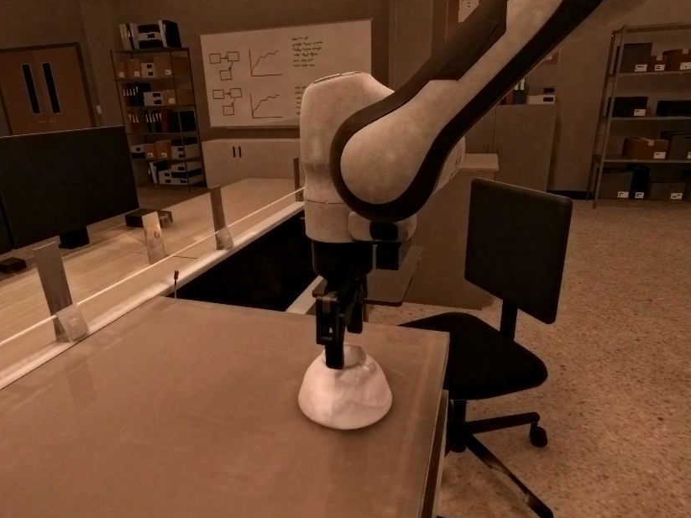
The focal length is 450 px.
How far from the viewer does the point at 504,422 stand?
161.9cm

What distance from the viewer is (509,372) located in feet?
4.45

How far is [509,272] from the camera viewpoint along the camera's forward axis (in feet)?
4.74

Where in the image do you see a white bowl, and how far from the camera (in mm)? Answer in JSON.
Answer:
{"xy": [358, 403], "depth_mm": 569}

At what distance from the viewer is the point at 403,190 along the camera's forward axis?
36.9 cm

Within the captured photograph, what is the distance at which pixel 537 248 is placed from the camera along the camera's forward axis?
4.336ft

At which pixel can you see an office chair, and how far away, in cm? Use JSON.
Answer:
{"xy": [502, 265], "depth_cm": 146.9}

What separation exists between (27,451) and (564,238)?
49.34 inches

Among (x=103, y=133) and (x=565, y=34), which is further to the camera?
(x=103, y=133)

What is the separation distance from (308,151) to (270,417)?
350 mm

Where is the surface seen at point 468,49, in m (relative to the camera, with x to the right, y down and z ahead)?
(0.090, -0.154, 0.332)

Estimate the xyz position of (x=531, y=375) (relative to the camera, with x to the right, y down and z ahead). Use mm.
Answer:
(545, 343, 1340)

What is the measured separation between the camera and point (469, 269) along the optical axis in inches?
64.11

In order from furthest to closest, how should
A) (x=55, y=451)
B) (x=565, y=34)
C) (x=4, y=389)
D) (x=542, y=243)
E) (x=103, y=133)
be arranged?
(x=103, y=133)
(x=542, y=243)
(x=4, y=389)
(x=55, y=451)
(x=565, y=34)

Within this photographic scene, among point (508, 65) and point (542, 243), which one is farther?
point (542, 243)

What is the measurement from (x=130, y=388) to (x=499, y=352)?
1.15 m

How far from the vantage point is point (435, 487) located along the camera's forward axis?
2.052ft

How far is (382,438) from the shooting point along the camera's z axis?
0.56m

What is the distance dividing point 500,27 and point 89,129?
5.598 ft
